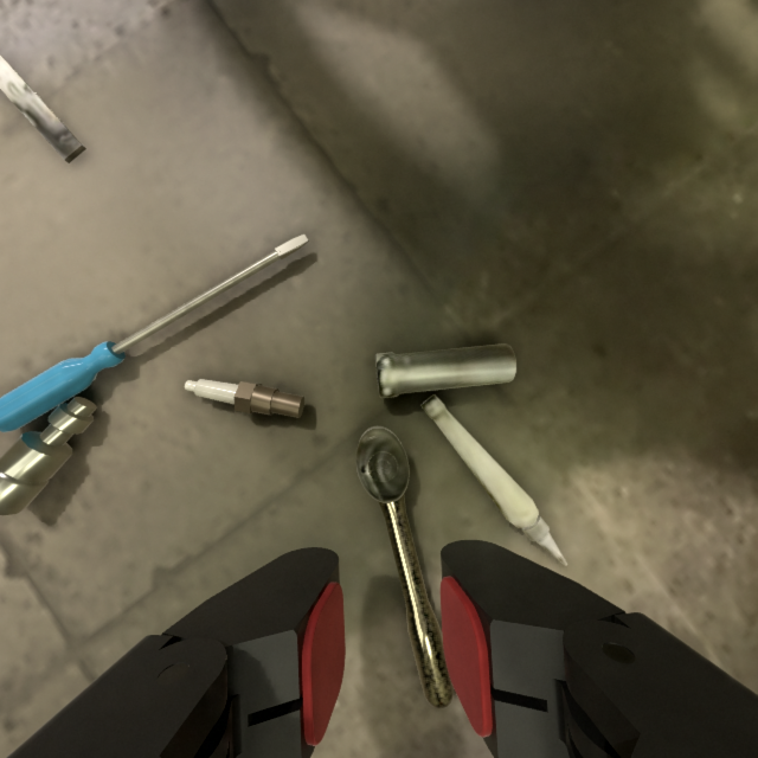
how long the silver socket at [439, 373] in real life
It comes to about 7.7 cm.

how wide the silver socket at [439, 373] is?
I'd say 2.2 cm.

